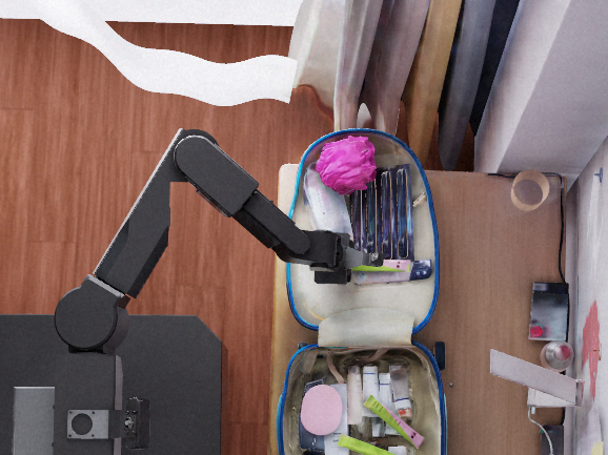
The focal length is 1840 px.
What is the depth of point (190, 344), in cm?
423.5
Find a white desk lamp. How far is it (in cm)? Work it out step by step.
Location: (545, 381)
Endpoints: (490, 371), (581, 403)
Span in the image = √((581 − 490)² + (403 − 371)²) = 96 px
Actual span ≈ 19.0 cm
Distance = focal length × actual span ÷ span in the image = 1840 × 19.0 ÷ 96 = 364.2 cm
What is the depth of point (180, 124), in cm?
457.8
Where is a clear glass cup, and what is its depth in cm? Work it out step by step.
Location: (533, 189)
Endpoints: (514, 204), (543, 175)
Span in the image = √((543 − 514)² + (204 − 175)²) = 41 px
Actual span ≈ 8.6 cm
Distance = focal length × actual span ÷ span in the image = 1840 × 8.6 ÷ 41 = 386.0 cm
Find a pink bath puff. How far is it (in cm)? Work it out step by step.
Location: (353, 169)
Endpoints: (318, 173), (374, 157)
Span in the image = √((374 − 318)² + (173 − 157)²) = 58 px
Actual span ≈ 11.7 cm
Distance = focal length × actual span ÷ span in the image = 1840 × 11.7 ÷ 58 = 371.2 cm
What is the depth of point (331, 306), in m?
3.673
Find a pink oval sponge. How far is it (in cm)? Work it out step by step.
Location: (327, 411)
Endpoints: (321, 384), (321, 434)
Span in the image = 434 − 384 = 50 px
Actual span ≈ 9.9 cm
Distance = focal length × actual span ÷ span in the image = 1840 × 9.9 ÷ 50 = 364.3 cm
